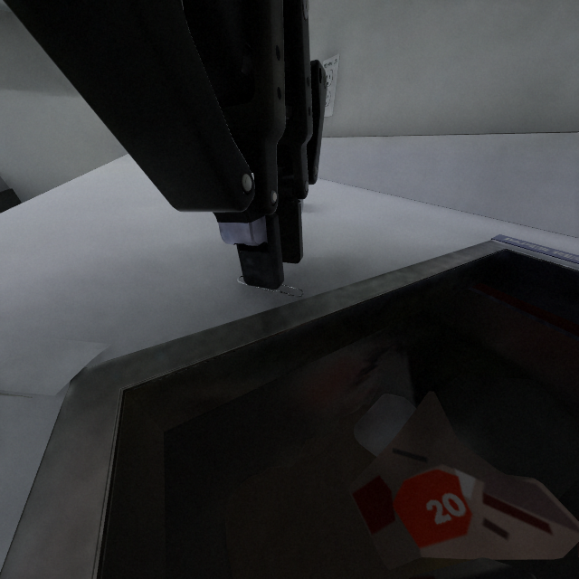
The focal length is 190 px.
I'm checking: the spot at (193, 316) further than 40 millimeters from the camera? Yes
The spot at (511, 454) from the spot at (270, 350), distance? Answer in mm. 368
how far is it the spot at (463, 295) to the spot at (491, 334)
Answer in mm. 69
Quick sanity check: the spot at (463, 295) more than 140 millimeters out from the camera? Yes
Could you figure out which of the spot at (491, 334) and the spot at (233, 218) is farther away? spot at (491, 334)
